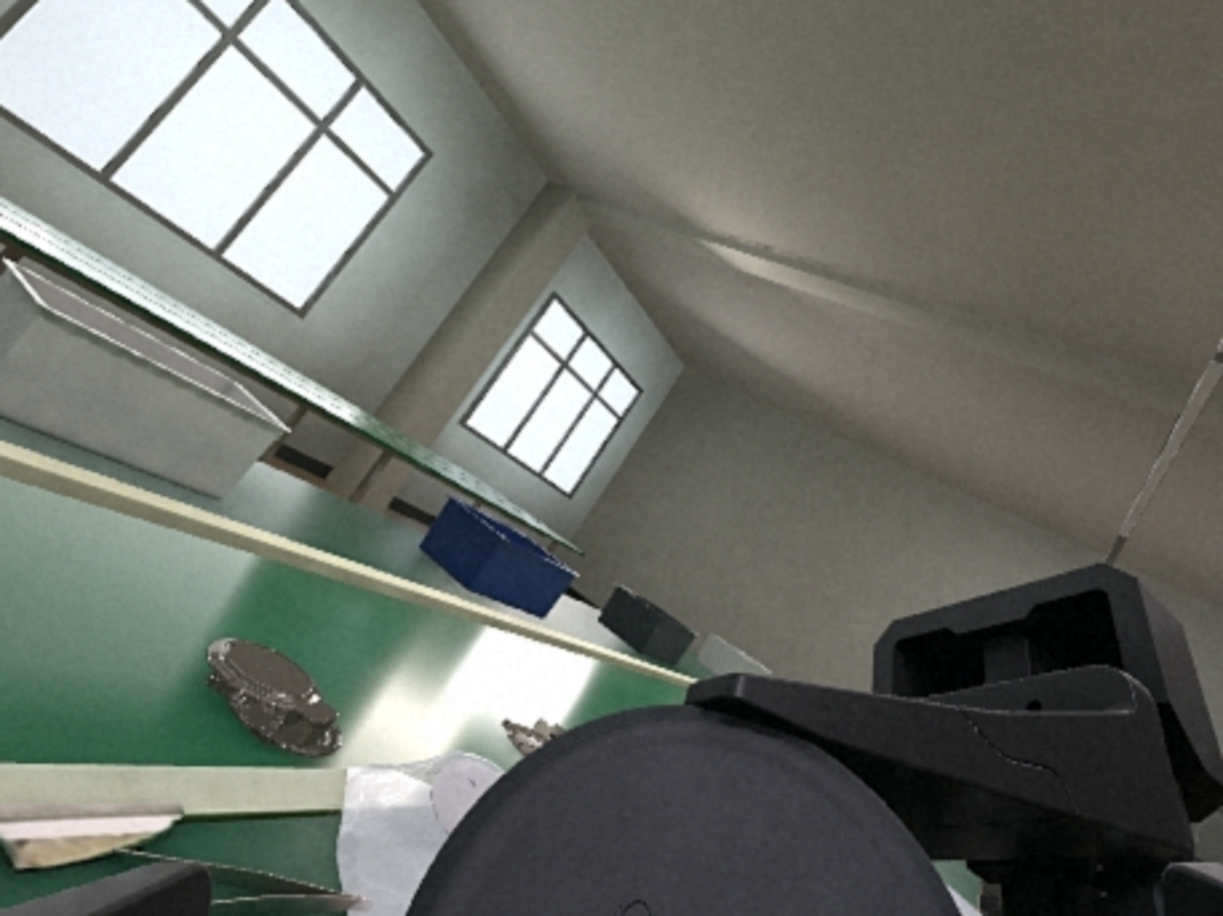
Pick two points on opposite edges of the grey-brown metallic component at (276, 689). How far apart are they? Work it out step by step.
Actual size: about 10.8 cm
Edges: (211, 643), (330, 728)
Apparent size = sqrt((330 - 211)^2 + (728 - 643)^2) = 146 px
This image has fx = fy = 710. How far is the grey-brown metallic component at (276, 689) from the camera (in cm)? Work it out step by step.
Distance from the camera = focal length * actual size / apparent size = 710 * 10.8 / 146 = 52.5 cm
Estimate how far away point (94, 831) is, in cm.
31.7
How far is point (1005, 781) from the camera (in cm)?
9.8
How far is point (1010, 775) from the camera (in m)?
0.099
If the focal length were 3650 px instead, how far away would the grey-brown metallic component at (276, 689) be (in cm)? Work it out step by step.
Distance from the camera = focal length * actual size / apparent size = 3650 * 10.8 / 146 = 270.0 cm
